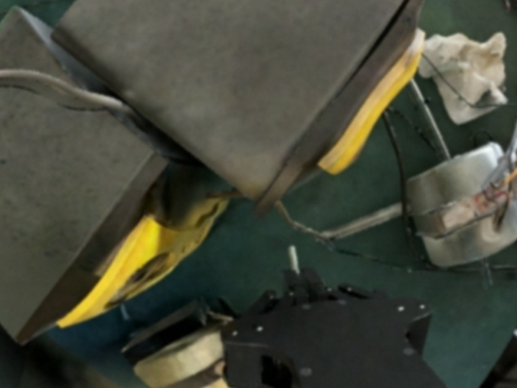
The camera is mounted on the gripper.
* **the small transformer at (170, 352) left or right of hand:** Left
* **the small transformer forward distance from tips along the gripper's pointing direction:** 4.0 cm
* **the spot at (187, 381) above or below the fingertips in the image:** Below
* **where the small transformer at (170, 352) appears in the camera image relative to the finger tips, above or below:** Below
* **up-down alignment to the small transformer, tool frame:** Down by 8.0 cm
